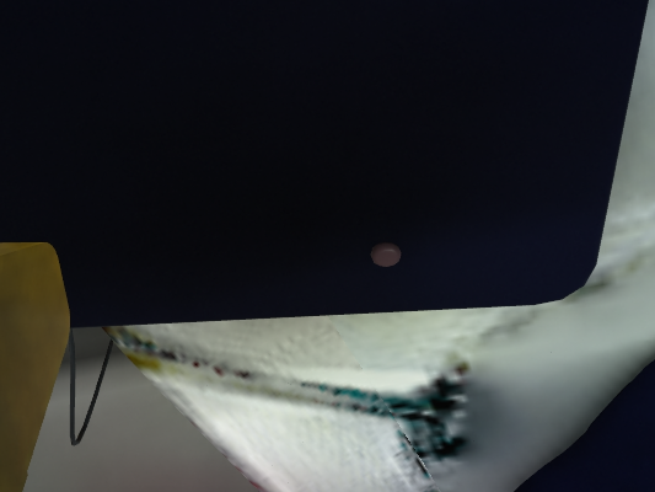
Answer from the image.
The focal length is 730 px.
Q1. From where the camera stands, is the spot at pixel [219, 410] or the spot at pixel [500, 126] closer? Answer in a sentence.
A1. The nearer to the camera, of the spot at pixel [219, 410] and the spot at pixel [500, 126], is the spot at pixel [500, 126].

Q2. The spot at pixel [173, 491] or the spot at pixel [560, 244], which one's closer? Answer in a sentence.
A2. Measured from the camera, the closer of the spot at pixel [560, 244] and the spot at pixel [173, 491] is the spot at pixel [560, 244].

Q3. From the camera, how far is the spot at pixel [648, 172]? [meters] Answer in a sentence.
A3. In camera coordinates, the spot at pixel [648, 172] has a depth of 0.155m.

Q4. For the log: distance between the spot at pixel [648, 172] and the spot at pixel [173, 491]? [meters] Reply in plain English.
A4. Straight-line distance, the spot at pixel [648, 172] to the spot at pixel [173, 491]: 0.988m.

Q5. How far is the spot at pixel [487, 258] from me, looking through this camera? [meters] Tell me briefly.
A5. The depth at the spot at pixel [487, 258] is 0.164m.

Q6. Depth of the spot at pixel [384, 455] from the viewer? [meters] Answer in a sentence.
A6. The spot at pixel [384, 455] has a depth from the camera of 0.241m.

Q7. How far is the spot at pixel [219, 410] located from the spot at pixel [500, 126]? [meters] Answer in a sentence.
A7. The distance separating the spot at pixel [219, 410] and the spot at pixel [500, 126] is roughly 0.125m.

